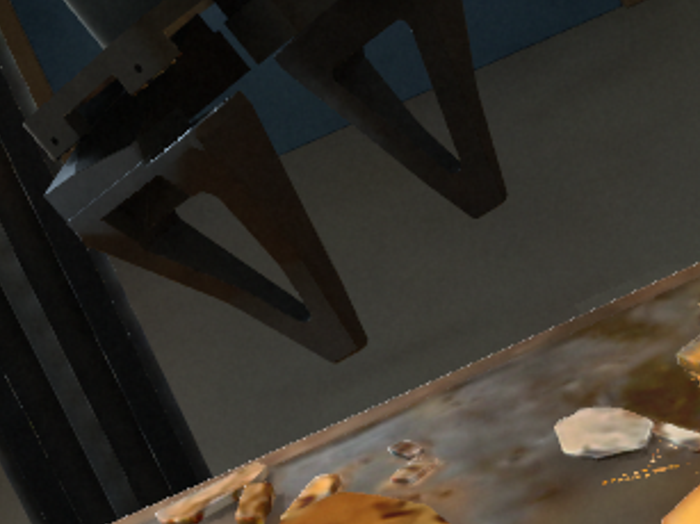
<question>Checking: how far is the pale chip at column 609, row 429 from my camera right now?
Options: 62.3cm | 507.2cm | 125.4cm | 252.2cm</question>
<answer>62.3cm</answer>
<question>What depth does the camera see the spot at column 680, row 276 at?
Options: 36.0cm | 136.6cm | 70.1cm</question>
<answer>70.1cm</answer>
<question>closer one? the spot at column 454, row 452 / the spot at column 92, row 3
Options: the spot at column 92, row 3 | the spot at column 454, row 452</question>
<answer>the spot at column 92, row 3</answer>
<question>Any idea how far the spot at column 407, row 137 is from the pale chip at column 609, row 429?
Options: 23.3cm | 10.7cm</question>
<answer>10.7cm</answer>
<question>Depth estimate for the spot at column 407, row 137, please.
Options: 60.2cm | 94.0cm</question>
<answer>60.2cm</answer>
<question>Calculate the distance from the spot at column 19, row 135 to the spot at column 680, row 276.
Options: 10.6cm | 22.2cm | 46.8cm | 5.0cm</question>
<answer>46.8cm</answer>
